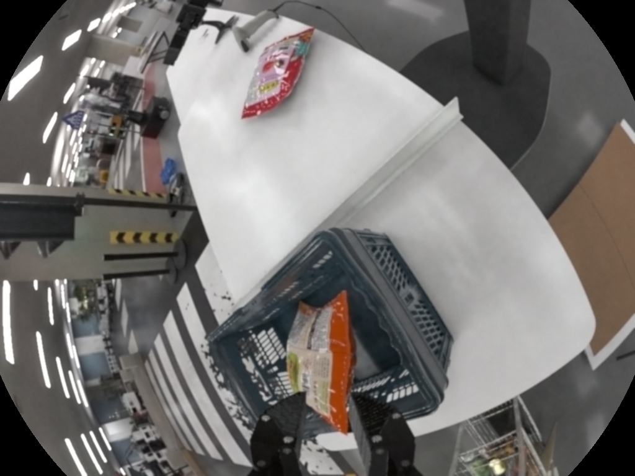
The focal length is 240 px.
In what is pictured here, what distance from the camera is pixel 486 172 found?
265 millimetres

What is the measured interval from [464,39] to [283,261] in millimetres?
1063

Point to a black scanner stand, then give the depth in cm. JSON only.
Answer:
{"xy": [218, 25], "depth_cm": 71.5}

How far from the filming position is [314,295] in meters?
0.418

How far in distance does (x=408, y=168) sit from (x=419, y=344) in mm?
250

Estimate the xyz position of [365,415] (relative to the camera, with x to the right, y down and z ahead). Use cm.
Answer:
(3.0, 11.3, 12.0)

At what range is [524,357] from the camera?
0.725 feet

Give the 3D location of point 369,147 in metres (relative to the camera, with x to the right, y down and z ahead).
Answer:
(0.085, -0.149, 0.365)

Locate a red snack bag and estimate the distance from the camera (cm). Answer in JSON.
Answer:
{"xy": [268, 70], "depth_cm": 41.9}

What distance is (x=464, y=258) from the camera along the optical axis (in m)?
0.285

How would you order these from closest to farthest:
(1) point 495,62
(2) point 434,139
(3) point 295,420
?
(3) point 295,420 < (2) point 434,139 < (1) point 495,62

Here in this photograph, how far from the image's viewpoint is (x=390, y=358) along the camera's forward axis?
0.336 metres

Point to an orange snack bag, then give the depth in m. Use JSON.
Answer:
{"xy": [332, 336], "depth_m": 0.245}

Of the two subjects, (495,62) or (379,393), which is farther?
(495,62)

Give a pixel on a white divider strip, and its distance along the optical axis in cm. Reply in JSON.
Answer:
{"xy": [401, 155], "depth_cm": 30.8}

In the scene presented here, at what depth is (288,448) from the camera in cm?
8.4

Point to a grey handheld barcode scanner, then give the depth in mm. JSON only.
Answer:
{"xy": [239, 33], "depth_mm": 496}

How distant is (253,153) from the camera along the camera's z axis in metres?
0.521

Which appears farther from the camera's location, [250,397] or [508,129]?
[508,129]

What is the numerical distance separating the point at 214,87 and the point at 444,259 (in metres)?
0.855

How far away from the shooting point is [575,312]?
0.179m

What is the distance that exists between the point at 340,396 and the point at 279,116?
52.6cm

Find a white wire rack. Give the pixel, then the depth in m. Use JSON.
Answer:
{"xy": [458, 447], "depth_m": 0.526}
